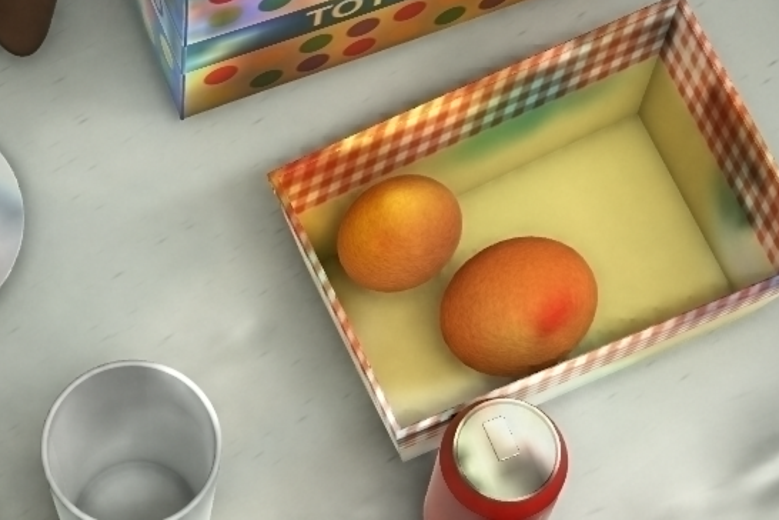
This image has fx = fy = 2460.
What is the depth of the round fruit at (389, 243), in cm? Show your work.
Real size ≈ 7.5 cm
Edge pixels: (353, 280), (446, 187)
Size in pixels = √((446 − 353)² + (280 − 187)²) = 132 px
Depth = focal length × real size ÷ size in pixels = 2460 × 7.5 ÷ 132 = 139.8 cm
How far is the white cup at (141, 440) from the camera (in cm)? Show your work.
Real size ≈ 8.8 cm
Edge pixels: (39, 440), (222, 440)
Size in pixels = 222 − 39 = 183 px
Depth = focal length × real size ÷ size in pixels = 2460 × 8.8 ÷ 183 = 118.3 cm
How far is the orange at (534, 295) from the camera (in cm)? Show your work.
Real size ≈ 8.8 cm
Edge pixels: (451, 352), (586, 261)
Size in pixels = √((586 − 451)² + (352 − 261)²) = 163 px
Depth = focal length × real size ÷ size in pixels = 2460 × 8.8 ÷ 163 = 132.8 cm
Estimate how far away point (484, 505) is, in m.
1.235
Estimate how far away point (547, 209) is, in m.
1.429
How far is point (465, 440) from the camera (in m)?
1.244
